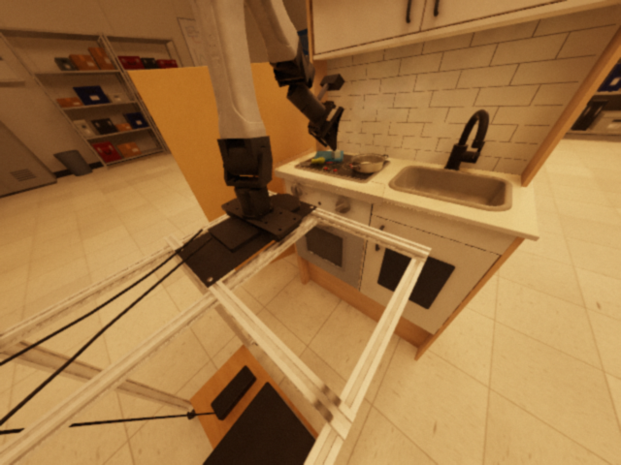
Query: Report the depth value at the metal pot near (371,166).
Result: Roughly 52.4 cm.
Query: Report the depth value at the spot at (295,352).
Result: Roughly 79.8 cm.
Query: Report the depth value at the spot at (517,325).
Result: Roughly 80.3 cm.
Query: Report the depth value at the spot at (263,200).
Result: Roughly 35.4 cm.
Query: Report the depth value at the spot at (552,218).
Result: Roughly 132.1 cm.
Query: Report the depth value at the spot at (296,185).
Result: Roughly 61.7 cm.
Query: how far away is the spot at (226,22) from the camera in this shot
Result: Roughly 23.2 cm.
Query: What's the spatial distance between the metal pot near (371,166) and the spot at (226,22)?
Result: Roughly 41.4 cm.
